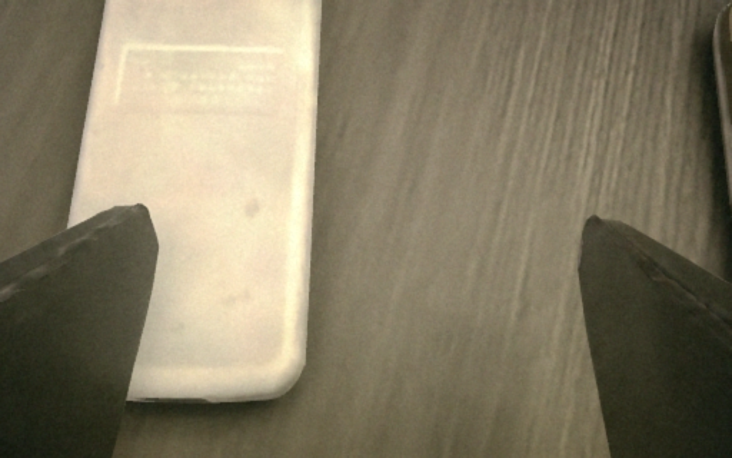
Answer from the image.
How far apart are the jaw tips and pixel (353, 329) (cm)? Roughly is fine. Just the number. 6
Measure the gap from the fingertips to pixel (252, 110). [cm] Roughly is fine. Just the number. 6
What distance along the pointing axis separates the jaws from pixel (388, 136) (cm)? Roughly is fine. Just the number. 5
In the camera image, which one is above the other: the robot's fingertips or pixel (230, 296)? the robot's fingertips
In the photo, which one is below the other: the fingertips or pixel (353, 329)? pixel (353, 329)
